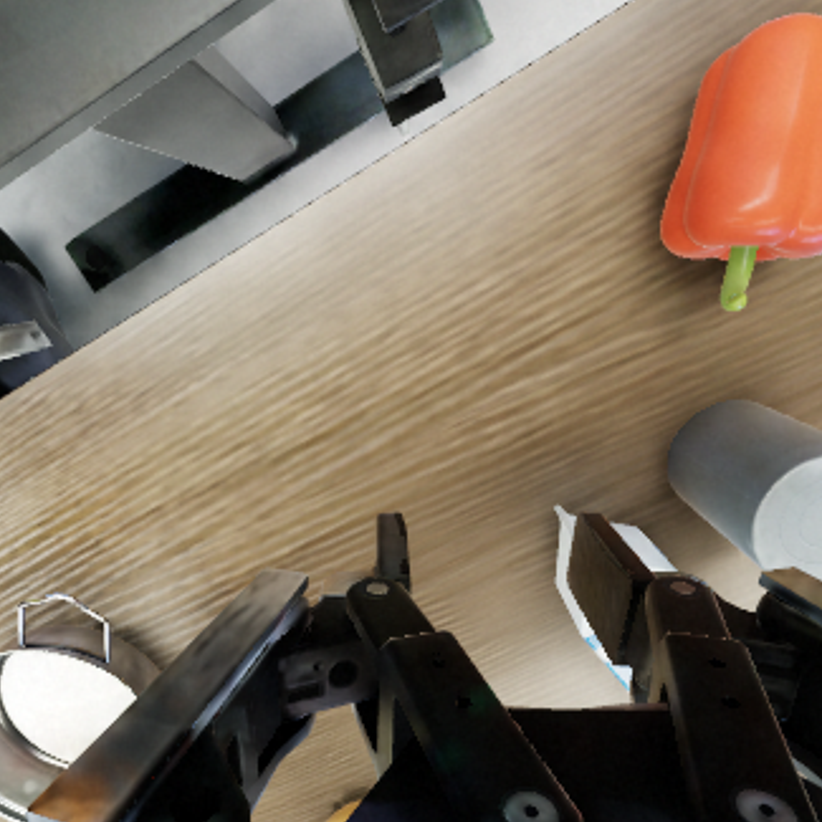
The lateral and vertical move bringing the gripper in line with the red pepper is 3.3 inches to the right and 3.3 inches up.
The axial distance from the jaws to the red pepper is 1.3 inches.
Measured from the fingertips, the grey cylinder is 3.8 inches away.
